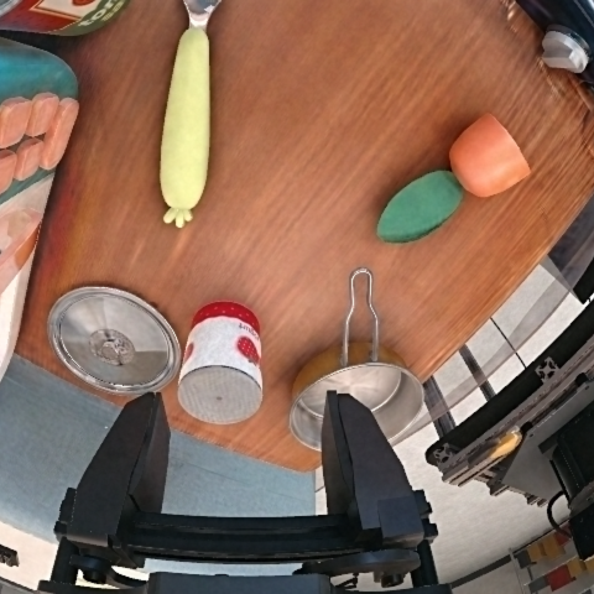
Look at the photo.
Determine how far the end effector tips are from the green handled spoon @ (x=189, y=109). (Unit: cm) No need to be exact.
Approx. 13 centimeters.
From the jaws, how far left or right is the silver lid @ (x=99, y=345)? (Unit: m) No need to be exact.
0.10 meters to the left.
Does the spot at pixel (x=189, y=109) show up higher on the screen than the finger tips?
Yes.
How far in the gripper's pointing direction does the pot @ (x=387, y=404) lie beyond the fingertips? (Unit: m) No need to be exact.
Approx. 0.11 meters.
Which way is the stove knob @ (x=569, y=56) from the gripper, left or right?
Right.
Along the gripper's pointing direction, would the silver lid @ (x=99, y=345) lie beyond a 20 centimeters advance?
No.
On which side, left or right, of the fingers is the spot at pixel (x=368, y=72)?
Right.
